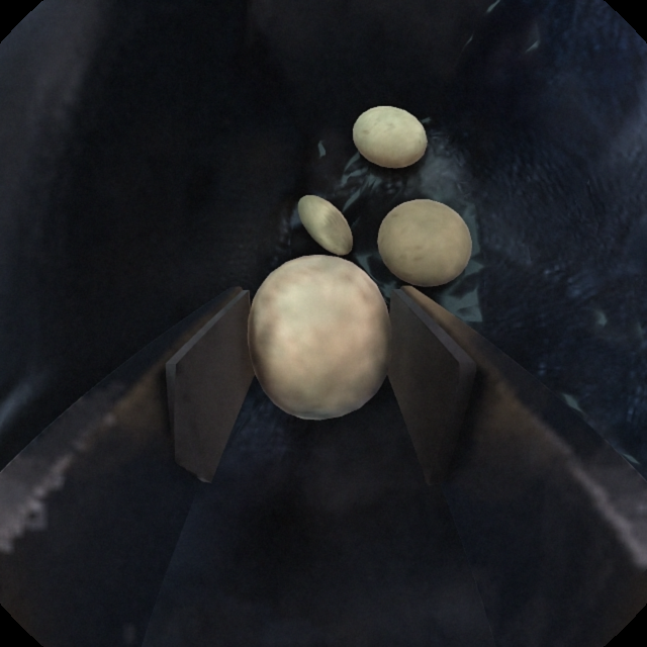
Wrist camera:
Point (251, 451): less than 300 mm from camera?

Yes.

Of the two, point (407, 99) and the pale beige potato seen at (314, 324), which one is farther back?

Point (407, 99).

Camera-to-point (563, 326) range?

89 mm.

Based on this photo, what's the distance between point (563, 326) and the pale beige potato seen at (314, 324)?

97 mm.

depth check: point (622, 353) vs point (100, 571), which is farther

Point (622, 353).

